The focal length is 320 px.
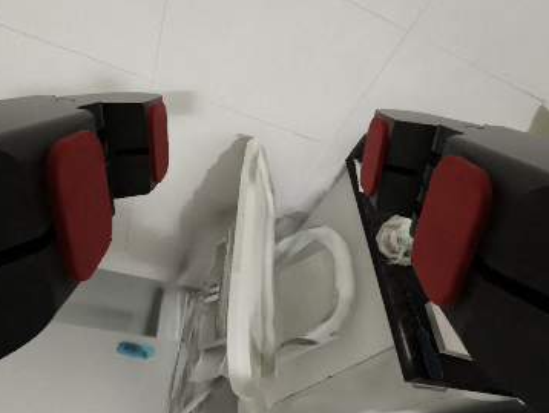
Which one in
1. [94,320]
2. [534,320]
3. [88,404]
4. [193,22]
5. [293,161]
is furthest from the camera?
[94,320]

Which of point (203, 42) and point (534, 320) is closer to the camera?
point (534, 320)

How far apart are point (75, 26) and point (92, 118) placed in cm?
84.2

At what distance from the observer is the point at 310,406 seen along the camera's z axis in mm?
1001

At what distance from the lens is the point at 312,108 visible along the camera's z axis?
0.875 m

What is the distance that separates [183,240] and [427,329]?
37.69 inches

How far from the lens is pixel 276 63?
2.566 ft

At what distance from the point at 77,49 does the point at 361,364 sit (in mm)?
1003

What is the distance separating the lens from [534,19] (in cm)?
73.4

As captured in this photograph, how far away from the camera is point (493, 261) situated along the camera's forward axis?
0.207ft

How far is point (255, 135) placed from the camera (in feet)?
3.069

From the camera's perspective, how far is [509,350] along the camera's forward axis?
6.3cm

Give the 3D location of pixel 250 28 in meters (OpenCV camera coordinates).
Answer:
(-0.063, -0.409, 0.720)

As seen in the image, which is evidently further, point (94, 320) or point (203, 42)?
point (94, 320)

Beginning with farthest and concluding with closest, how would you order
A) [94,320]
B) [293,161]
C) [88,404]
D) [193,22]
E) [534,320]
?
[94,320] > [88,404] > [293,161] > [193,22] > [534,320]

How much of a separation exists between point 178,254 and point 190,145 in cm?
60.8

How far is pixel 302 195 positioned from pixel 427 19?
604mm

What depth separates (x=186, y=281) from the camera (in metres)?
1.556

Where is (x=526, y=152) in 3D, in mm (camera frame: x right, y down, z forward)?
(55, -12, 73)

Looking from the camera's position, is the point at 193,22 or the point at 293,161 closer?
the point at 193,22

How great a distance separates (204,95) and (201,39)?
0.470 ft

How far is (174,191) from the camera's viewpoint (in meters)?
1.094

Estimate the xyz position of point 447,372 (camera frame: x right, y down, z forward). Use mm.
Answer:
(312, 305, 606)
